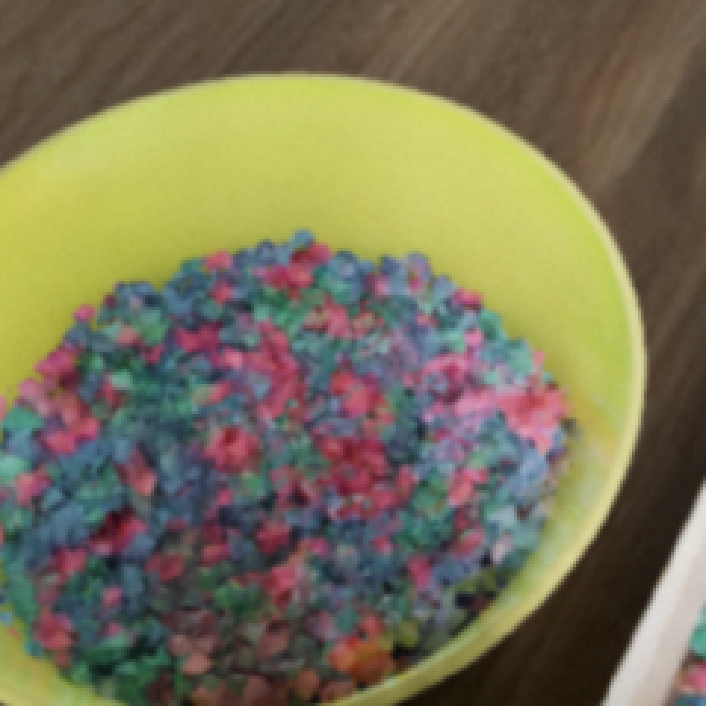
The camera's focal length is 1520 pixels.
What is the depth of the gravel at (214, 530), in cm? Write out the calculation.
Physical span ≈ 13.5 cm
Opposite edges: (71, 685), (448, 280)
Apparent span = sqrt((448 - 71)^2 + (685 - 280)^2) = 553 px
Depth = focal length * physical span / apparent span = 1520 * 13.5 / 553 = 37.1 cm
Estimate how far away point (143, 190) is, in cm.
39.6
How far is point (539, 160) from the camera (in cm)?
36.9
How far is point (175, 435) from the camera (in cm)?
37.5
